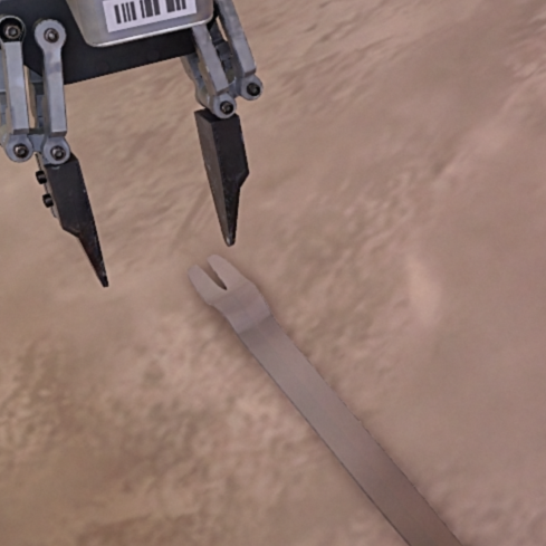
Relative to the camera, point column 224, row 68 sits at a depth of sixteen inches.
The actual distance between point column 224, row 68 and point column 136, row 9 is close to four inches.
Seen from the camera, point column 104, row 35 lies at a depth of twelve inches.
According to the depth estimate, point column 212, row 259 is twenty-two inches from the camera.
